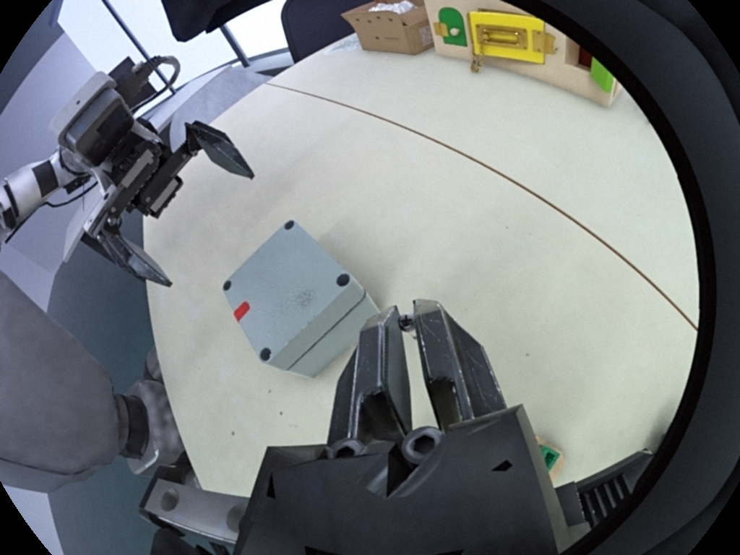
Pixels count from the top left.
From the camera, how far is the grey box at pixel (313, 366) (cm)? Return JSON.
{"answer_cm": 19.2}
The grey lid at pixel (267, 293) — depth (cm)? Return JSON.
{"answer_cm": 17.7}
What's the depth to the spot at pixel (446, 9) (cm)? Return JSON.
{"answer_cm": 29.7}
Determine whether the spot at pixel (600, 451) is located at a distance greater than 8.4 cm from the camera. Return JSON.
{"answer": true}
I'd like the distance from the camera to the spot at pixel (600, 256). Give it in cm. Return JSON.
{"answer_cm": 17.7}
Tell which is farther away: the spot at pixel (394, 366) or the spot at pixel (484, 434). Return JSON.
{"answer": "spot at pixel (394, 366)"}
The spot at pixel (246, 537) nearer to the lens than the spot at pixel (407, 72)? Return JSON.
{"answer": true}
